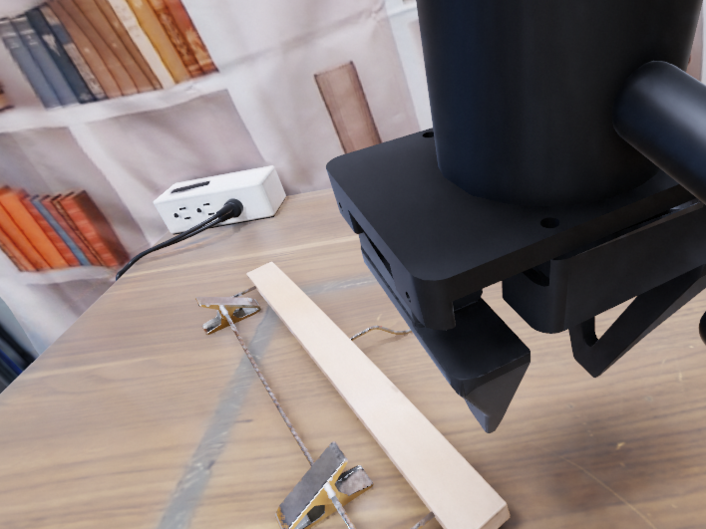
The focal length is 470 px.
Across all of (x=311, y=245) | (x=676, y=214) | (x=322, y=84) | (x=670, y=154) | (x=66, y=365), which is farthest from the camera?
(x=322, y=84)

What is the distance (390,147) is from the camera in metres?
0.14

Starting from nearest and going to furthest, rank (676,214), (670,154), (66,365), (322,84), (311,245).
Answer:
(670,154)
(676,214)
(66,365)
(311,245)
(322,84)

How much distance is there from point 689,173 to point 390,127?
1.983 ft

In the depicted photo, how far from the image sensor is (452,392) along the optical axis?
0.29 m

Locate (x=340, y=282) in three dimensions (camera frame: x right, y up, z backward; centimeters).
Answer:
(-0.5, -2.1, -45.7)

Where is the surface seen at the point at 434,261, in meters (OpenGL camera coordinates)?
(0.017, 0.000, -0.089)

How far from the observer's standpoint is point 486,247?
3.50 inches

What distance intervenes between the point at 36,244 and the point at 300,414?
1.988 ft

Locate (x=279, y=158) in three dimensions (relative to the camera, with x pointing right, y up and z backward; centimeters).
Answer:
(-8.3, 13.2, -69.2)

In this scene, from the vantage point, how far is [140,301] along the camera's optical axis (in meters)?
0.54

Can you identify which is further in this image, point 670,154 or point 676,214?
point 676,214

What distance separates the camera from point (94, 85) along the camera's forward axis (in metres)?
0.69

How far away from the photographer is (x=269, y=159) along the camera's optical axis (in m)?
0.70

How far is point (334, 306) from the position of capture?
422 millimetres

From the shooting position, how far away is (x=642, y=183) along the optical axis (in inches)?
3.70

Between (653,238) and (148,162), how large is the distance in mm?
715

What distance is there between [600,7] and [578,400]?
230mm

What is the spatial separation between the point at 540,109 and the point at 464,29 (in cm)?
1.9

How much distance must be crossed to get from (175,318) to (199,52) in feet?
1.09

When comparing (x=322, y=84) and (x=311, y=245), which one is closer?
(x=311, y=245)

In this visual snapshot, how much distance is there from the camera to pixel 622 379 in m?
0.25

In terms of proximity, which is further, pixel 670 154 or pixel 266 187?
pixel 266 187
